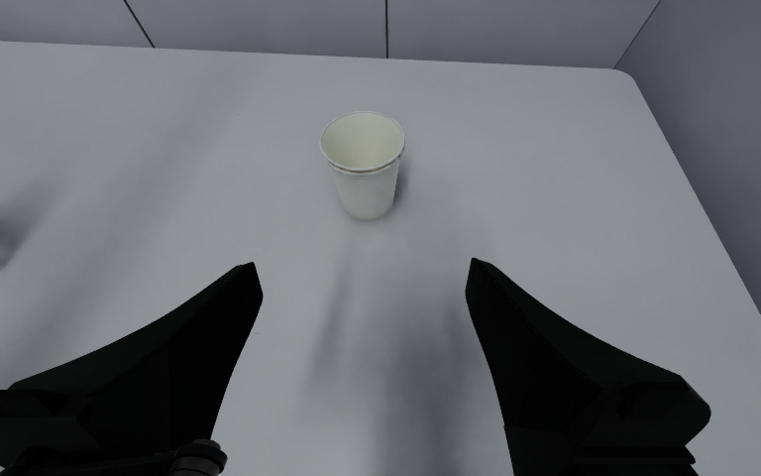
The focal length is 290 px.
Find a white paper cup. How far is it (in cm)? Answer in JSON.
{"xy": [380, 145], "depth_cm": 29.0}
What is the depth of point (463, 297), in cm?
26.5
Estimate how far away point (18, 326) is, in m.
0.260
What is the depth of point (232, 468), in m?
0.205
